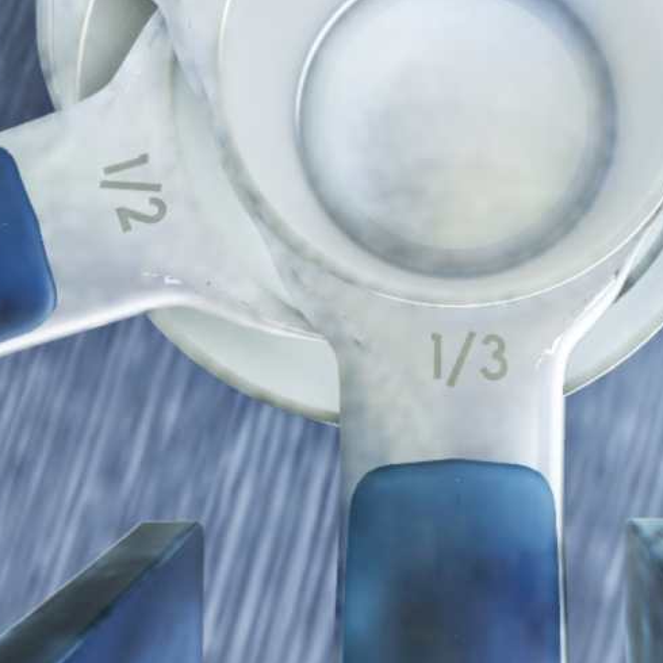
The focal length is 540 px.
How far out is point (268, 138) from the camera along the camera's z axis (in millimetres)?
77

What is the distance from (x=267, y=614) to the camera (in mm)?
122

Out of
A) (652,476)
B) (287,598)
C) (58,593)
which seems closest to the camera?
(58,593)

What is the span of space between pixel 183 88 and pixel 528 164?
52 millimetres

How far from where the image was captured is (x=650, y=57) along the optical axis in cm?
6.2

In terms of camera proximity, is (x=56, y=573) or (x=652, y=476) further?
(x=56, y=573)

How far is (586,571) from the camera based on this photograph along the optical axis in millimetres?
105

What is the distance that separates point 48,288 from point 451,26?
0.069 m

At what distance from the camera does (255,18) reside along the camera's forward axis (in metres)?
0.070

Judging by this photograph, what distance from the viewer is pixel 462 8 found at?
80 millimetres

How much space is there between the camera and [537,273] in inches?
2.52

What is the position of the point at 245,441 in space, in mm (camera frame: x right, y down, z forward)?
(-15, 21, 121)

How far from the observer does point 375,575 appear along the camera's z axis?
6.0cm

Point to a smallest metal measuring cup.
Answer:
[483,94]

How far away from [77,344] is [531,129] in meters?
0.102

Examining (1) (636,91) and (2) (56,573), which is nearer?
(1) (636,91)

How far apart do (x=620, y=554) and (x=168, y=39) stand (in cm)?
11.8

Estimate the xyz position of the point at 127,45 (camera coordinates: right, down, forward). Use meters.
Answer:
(-0.027, -0.042, 0.079)
